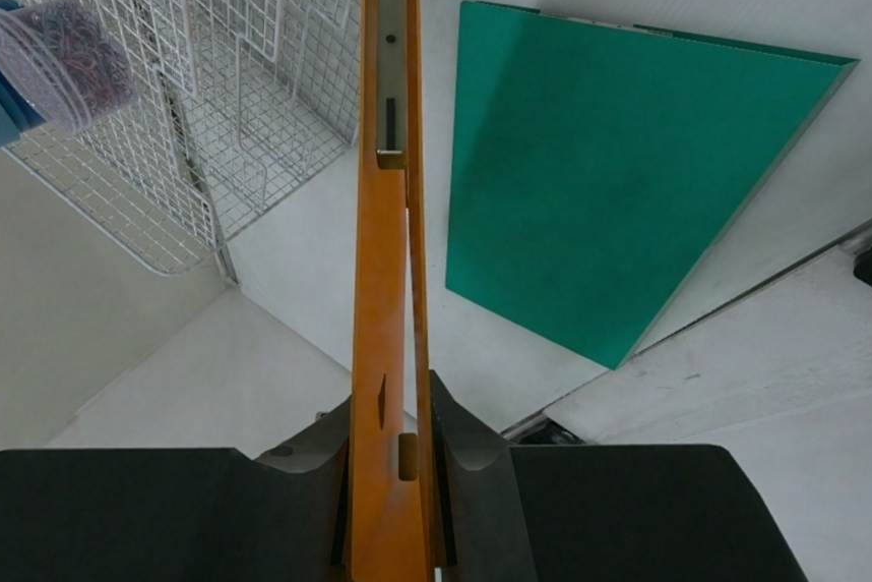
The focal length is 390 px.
How far in the gripper's pointing direction does the small clear round container seen at (64, 40) lie beyond the fingertips?
=> 162 mm.
I'm aiming for the small clear round container seen at (64, 40): left or right from here?
=> Left.
The distance from the gripper fingertips to the green folder seen at (660, 123) is what?
=> 264 mm.
teleop check: sideways distance from claw to point (613, 51)?
=> Right 138 mm.
Sideways adjustment for point (868, 225)?
=> Right 311 mm.
Along the line the hand is pointing, how far ahead of the fingertips does point (678, 351) lie?
=> 155 mm.
